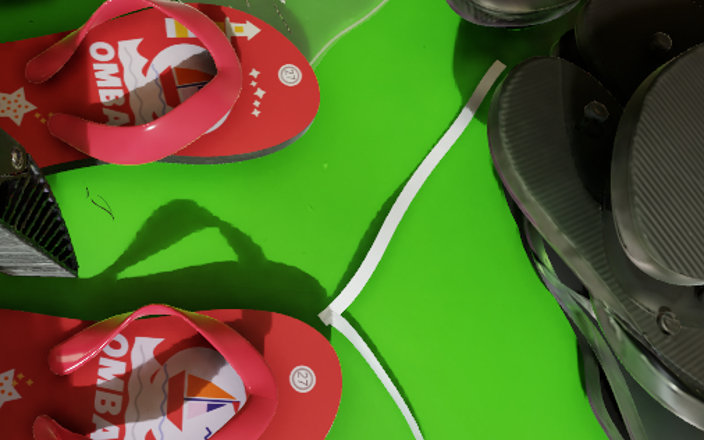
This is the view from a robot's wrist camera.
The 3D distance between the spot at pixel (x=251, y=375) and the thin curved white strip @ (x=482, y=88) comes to 22.4cm.
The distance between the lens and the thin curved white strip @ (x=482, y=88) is 33.6cm.
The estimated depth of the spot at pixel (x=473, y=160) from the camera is 32.3cm.
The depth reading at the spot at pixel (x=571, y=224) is 25.2cm.
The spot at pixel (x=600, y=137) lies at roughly 28.6cm from the camera.
